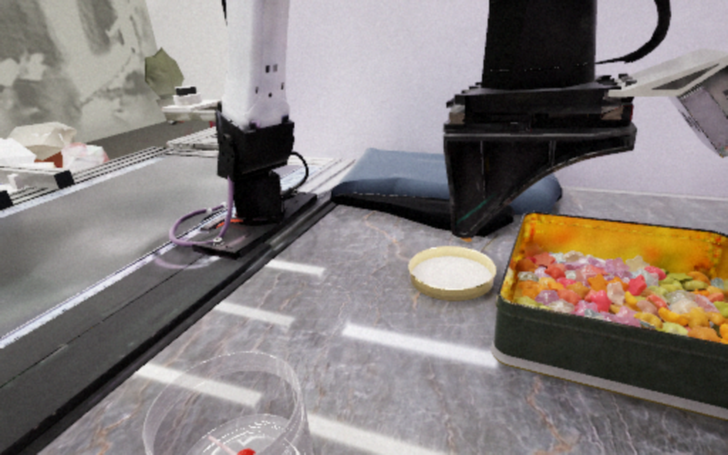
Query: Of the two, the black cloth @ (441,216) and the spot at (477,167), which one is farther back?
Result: The black cloth @ (441,216)
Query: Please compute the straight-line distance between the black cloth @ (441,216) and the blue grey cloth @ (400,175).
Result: 12.3 centimeters
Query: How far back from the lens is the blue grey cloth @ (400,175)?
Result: 63.1 centimeters
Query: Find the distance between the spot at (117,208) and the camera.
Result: 67.1 centimeters
